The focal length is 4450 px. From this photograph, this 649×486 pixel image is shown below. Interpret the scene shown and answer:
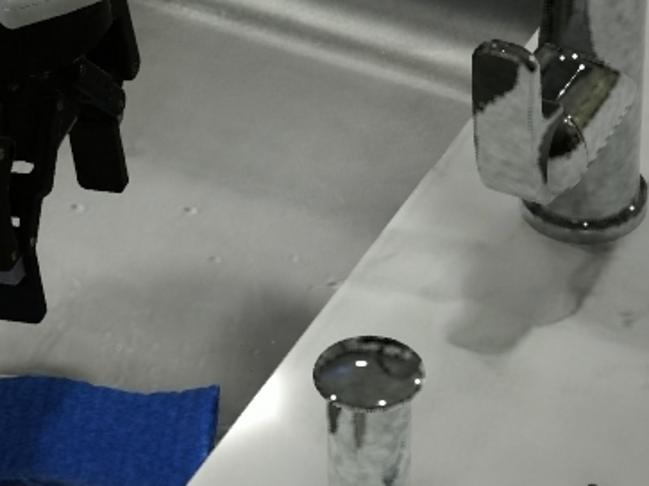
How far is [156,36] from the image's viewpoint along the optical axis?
2190mm

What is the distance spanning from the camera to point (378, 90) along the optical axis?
2156 mm

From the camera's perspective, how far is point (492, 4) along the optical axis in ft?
7.082

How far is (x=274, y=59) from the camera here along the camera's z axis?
217.5 cm

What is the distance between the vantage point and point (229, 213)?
2.091 meters

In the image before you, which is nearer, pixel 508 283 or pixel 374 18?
pixel 508 283

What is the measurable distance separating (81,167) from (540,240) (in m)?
0.282

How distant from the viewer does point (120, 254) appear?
2.070 m

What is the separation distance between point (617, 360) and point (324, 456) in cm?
12.0

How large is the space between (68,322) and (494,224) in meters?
0.380

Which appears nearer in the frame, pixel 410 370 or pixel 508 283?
pixel 410 370

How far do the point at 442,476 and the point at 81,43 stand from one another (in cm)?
28.6

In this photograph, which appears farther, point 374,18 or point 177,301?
point 374,18

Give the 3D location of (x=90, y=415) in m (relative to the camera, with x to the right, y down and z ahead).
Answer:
(-0.103, 0.076, 1.960)

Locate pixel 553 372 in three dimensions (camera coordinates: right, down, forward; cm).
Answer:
(8.4, 4.8, 164.0)

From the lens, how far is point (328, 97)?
215.3cm

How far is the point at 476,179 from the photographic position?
5.666 ft
